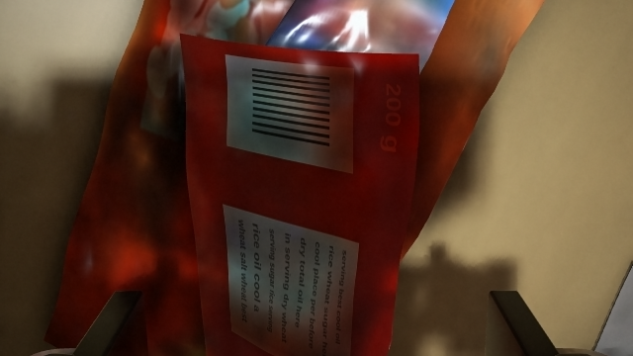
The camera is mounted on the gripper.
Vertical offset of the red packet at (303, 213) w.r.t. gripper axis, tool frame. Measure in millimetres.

21 up

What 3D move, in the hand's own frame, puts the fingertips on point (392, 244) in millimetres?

23 to the right, 10 up, 22 forward

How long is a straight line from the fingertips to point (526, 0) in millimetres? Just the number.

120

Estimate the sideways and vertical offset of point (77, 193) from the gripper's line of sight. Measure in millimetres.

82 to the left, 17 up

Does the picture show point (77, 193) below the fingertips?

no

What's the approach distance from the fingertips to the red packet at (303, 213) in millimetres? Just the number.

20

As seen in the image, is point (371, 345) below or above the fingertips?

below

